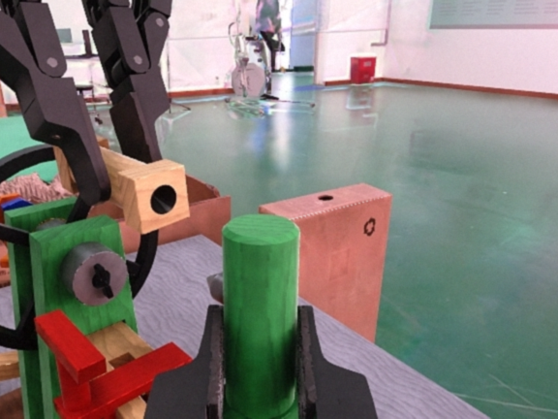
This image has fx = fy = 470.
Where along the depth axis is pixel <140, 302>, counting from the camera?
A) 1029 mm
B) 221 mm
C) 477 mm
D) 102 mm
C)
Say the depth of pixel <11, 85>.
A) 302 mm
B) 166 mm
C) 91 mm
D) 50 mm
B)
camera to pixel <77, 406> distance pls
A) 21 mm
B) 187 mm
C) 44 mm
D) 91 mm
B)
